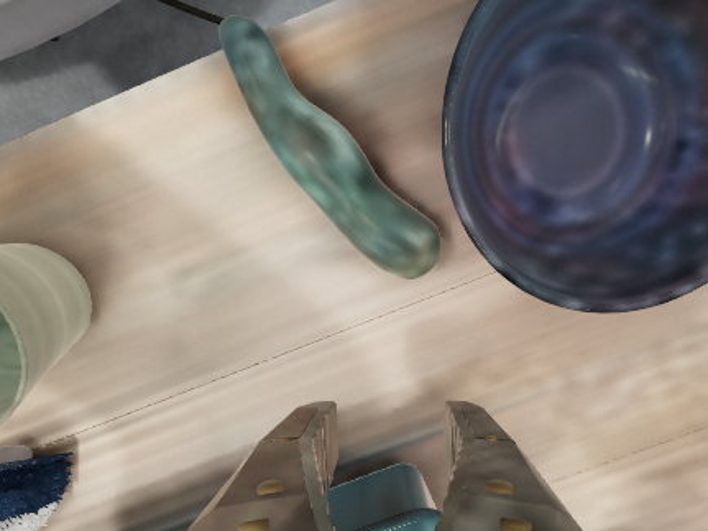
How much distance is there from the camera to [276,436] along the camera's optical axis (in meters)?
0.15

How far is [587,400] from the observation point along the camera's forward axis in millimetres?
292

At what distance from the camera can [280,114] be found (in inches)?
9.32

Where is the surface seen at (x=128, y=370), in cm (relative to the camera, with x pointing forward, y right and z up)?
(29.4, -12.9, -6.2)

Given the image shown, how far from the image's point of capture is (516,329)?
28.4cm

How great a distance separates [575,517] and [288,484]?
0.914 feet

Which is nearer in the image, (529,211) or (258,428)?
(529,211)

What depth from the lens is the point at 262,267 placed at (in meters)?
0.28

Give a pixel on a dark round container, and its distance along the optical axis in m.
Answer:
(666, 84), 0.238 m

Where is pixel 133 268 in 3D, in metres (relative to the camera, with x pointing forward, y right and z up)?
(0.282, -0.118, -0.004)

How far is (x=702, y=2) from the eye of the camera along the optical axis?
20.6cm

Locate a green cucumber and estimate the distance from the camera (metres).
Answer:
(408, 255), 0.241 metres

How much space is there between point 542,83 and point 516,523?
0.702 ft

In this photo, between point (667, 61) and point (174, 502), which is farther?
point (174, 502)

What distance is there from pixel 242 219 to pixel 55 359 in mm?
111

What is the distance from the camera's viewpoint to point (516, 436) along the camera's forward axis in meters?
0.30

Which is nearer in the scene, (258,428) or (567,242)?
(567,242)

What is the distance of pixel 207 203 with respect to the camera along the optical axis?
0.27m

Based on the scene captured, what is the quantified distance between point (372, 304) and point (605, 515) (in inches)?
8.51
